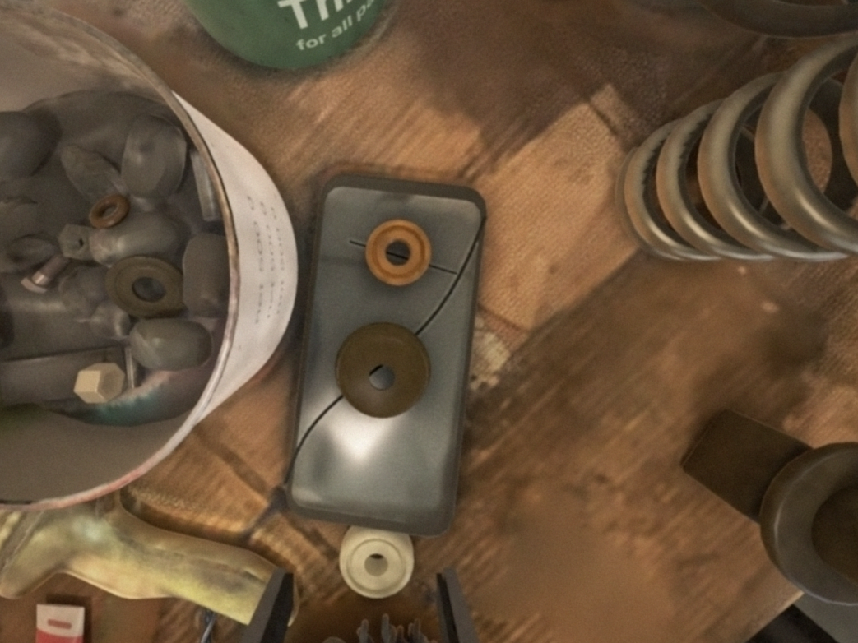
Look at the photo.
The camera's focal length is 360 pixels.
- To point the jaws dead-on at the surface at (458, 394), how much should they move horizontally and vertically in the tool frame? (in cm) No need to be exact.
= right by 4; up by 6
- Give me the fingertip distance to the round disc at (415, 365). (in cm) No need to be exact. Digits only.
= 8
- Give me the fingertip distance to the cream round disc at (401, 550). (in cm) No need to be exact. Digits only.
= 5
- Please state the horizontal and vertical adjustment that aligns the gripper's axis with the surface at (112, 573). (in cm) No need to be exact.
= left by 12; down by 3
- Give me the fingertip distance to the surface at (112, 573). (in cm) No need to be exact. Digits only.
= 13
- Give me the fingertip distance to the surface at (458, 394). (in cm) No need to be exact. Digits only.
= 8
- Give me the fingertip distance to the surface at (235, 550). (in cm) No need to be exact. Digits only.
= 9
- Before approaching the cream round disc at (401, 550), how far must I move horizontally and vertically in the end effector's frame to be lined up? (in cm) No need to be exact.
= right by 2; down by 2
